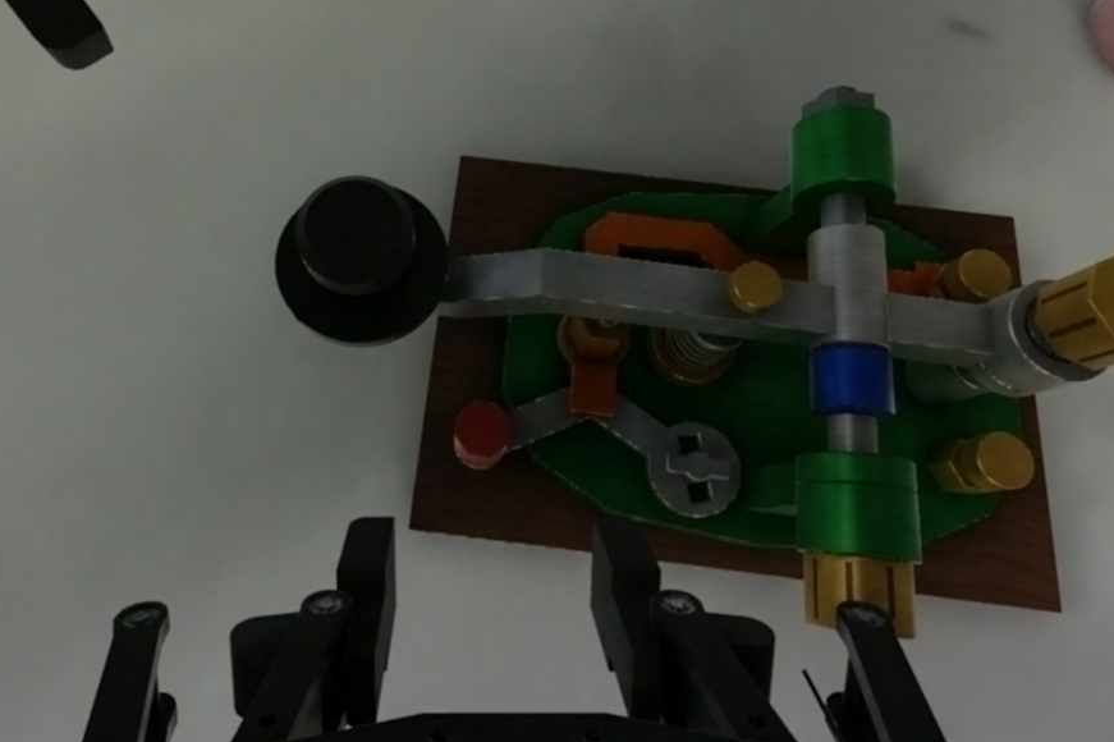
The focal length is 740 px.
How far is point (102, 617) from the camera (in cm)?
22.3
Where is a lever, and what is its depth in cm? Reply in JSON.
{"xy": [823, 321], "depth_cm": 17.1}
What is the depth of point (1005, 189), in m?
0.270
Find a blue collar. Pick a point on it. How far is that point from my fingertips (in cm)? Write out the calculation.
Where the fingertips would meet: at (494, 568), depth ≈ 13.2 cm
Blue collar: at (837, 381), depth ≈ 16.7 cm
Forward = object depth - fingertip depth = 16.7 - 13.2 = 3.5 cm
Right of the fingertips ≈ 7.9 cm
Down from the fingertips ≈ -3.0 cm
Distance = √(forward² + right² + down²) = √(3.5² + 7.9² + (-3.0)²) = 9.1 cm
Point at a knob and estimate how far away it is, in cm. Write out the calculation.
Pixel: (357, 234)
Edge pixels: (354, 175), (354, 296)
Span in the image = 296 - 175 = 121 px
True span ≈ 2.7 cm
Distance from the camera = focal length × true span / span in the image = 740 × 2.7 / 121 = 16.5 cm
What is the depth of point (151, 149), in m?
0.273
